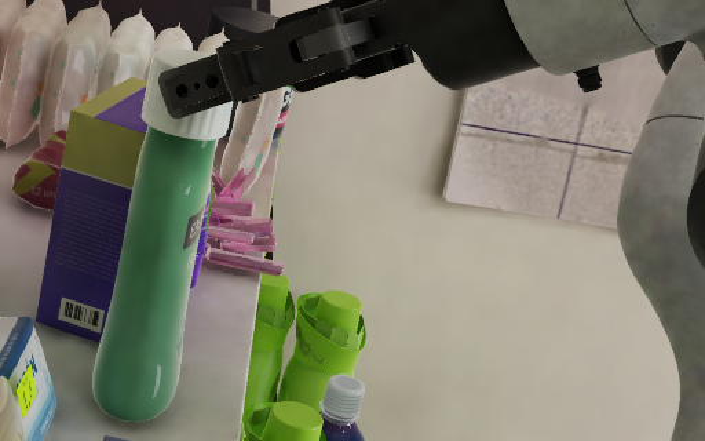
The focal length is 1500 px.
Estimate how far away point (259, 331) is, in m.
1.27
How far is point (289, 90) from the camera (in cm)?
120.6
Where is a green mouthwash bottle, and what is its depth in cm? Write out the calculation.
Position in the image: (174, 193)
Edge pixels: (126, 421), (185, 138)
Size in pixels = √((185 - 126)² + (421 - 138)²) = 289 px
Actual size ≈ 14.4 cm
Distance from the camera = focal length · actual size / size in pixels = 1500 · 14.4 / 289 = 74.7 cm
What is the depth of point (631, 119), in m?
1.42
